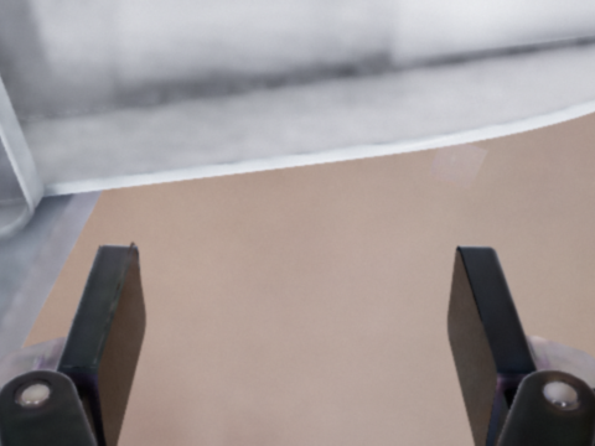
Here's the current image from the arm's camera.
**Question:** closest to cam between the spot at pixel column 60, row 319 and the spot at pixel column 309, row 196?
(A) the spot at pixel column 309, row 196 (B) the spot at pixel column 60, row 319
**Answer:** A

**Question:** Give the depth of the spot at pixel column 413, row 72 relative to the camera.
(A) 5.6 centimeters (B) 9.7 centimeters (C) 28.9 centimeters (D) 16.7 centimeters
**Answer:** C

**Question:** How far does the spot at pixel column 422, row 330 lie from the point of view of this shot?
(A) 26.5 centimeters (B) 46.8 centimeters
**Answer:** B

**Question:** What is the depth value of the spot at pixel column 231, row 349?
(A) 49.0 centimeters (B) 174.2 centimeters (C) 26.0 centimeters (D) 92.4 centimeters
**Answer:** A

